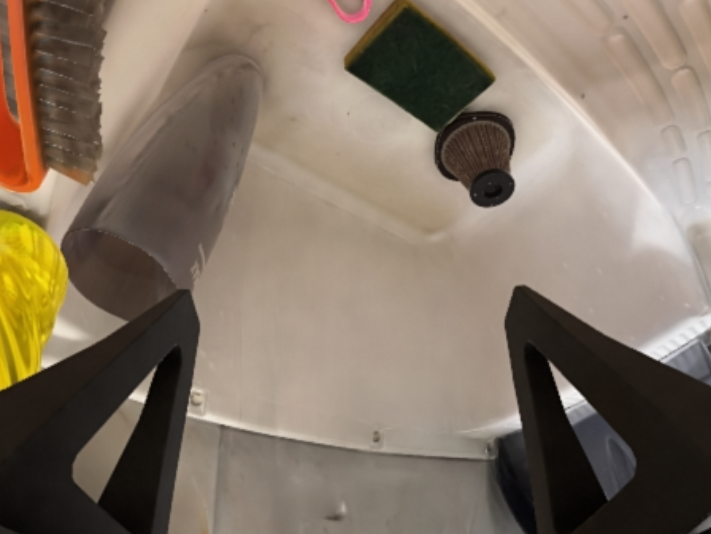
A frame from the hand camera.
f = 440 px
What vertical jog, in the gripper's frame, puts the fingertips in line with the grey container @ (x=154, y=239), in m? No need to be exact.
Down: 0.06 m.
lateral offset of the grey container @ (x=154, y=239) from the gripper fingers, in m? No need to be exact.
Left: 0.11 m.
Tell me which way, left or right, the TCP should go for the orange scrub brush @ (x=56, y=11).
Left.
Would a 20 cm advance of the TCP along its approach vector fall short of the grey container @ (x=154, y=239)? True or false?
False.
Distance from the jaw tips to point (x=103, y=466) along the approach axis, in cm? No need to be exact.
2 cm.
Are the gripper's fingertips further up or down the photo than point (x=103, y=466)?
Up.
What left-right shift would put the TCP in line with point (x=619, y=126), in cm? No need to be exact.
Right: 18 cm.
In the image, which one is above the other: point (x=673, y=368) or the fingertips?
The fingertips.
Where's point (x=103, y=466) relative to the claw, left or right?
Left.
